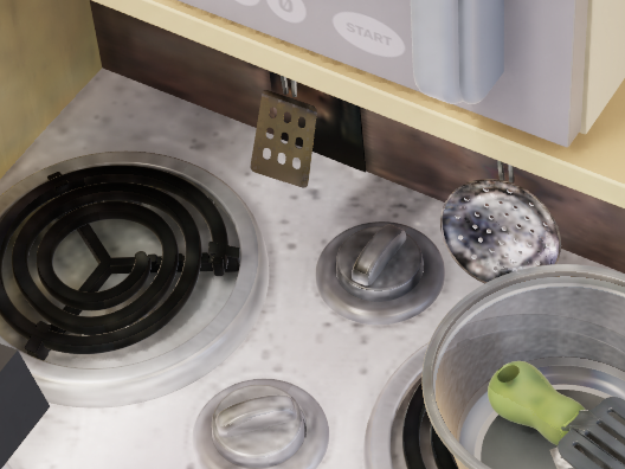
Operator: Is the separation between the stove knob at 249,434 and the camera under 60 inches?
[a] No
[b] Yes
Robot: b
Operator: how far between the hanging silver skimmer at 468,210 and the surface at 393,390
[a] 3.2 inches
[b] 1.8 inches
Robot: a
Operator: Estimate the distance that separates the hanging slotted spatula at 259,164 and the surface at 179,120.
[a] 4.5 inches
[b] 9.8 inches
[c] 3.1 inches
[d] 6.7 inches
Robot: a
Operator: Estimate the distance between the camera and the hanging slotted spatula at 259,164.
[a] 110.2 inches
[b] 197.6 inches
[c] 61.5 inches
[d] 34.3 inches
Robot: d
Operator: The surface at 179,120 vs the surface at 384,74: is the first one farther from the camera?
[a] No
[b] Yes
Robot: b
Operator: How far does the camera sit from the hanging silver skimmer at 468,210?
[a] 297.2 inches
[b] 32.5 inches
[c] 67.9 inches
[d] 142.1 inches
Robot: b
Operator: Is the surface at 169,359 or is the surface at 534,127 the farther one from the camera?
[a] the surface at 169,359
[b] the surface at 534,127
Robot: a
